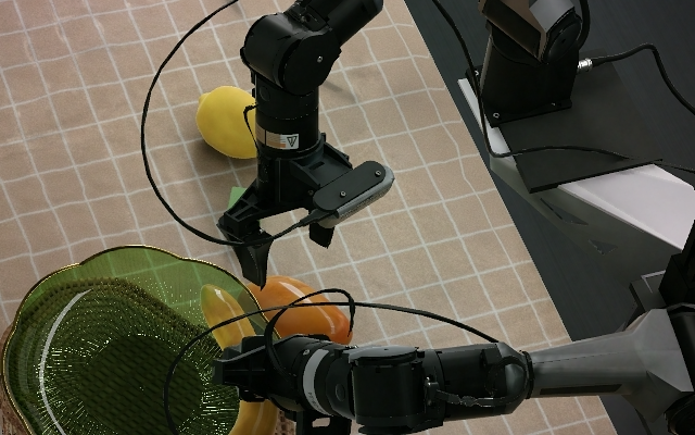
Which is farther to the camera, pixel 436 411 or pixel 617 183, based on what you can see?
pixel 617 183

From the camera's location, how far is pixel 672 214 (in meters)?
2.468

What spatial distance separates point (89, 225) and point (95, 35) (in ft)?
0.818

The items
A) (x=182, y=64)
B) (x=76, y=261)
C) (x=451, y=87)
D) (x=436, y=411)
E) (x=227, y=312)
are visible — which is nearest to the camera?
(x=436, y=411)

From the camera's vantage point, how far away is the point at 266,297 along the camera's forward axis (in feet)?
7.483

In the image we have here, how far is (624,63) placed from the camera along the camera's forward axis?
11.755 feet

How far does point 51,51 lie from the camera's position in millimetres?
2494

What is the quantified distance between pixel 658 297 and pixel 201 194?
47.7 centimetres

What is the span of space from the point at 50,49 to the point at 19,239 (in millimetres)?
250

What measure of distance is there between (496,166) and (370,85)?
16.0 centimetres

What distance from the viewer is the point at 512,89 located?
2.482 meters

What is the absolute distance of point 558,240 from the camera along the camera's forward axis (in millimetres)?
3367

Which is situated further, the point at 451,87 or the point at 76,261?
the point at 451,87

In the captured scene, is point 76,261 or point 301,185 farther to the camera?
point 76,261

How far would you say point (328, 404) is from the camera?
1.857 m

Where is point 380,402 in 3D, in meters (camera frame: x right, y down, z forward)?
(0.025, 0.141, 1.796)

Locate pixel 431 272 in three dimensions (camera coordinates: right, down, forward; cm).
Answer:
(8.5, 5.5, 237.8)

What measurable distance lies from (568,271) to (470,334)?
1.018 meters

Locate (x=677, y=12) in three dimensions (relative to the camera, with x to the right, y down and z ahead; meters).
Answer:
(0.510, -0.317, 3.658)

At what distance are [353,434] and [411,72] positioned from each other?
461 mm

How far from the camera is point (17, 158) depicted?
2405mm

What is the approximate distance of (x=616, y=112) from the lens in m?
2.535

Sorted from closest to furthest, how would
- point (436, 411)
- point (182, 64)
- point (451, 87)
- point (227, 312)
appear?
point (436, 411)
point (227, 312)
point (182, 64)
point (451, 87)
